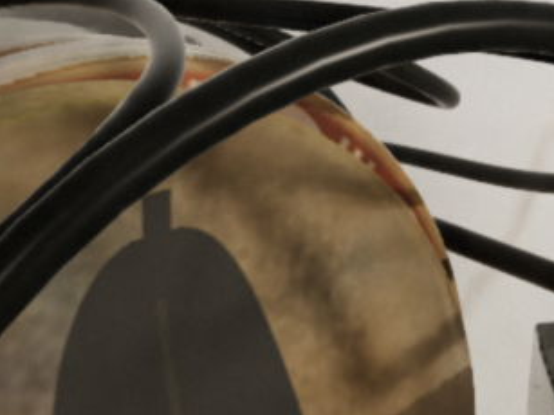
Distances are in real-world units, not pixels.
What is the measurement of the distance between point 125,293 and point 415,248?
37 mm

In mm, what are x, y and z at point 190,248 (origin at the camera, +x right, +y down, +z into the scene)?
(-9, 4, 129)

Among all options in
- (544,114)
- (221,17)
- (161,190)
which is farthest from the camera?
(544,114)

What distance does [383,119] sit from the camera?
19.1cm

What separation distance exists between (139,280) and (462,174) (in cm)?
5.4

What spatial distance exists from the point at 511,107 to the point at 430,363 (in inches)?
2.61

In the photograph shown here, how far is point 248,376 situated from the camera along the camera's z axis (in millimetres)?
137

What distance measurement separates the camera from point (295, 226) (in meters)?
0.14

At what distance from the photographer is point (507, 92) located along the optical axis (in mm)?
204

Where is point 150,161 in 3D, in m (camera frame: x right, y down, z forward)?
(-0.007, -0.003, 0.074)

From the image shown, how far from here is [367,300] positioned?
144mm

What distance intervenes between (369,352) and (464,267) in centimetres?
6.5

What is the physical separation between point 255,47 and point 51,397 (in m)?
0.06

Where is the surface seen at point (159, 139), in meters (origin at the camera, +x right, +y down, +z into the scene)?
(-0.007, -0.004, 0.074)

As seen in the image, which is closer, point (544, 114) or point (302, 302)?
point (302, 302)

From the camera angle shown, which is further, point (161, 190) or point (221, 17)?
point (161, 190)

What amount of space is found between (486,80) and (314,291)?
0.07 metres

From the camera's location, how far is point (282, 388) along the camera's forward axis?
14.0 centimetres

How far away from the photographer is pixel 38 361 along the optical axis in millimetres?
122

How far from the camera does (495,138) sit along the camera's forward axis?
20.5 cm

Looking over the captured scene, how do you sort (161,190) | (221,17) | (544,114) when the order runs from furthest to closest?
(544,114) > (161,190) > (221,17)

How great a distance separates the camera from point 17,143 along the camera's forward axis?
0.379 ft
